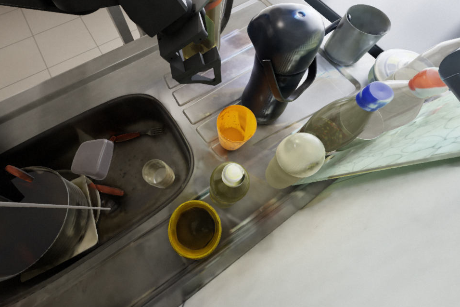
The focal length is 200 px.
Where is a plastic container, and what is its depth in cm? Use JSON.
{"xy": [94, 165], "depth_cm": 59.1}
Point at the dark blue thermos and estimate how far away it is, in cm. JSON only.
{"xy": [278, 35], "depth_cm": 30.7}
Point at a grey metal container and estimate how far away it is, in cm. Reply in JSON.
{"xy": [364, 19], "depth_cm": 55.4}
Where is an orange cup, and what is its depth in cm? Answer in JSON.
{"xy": [231, 123], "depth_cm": 49.5}
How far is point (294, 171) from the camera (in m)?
0.321
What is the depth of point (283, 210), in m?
0.396
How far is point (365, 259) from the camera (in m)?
0.137
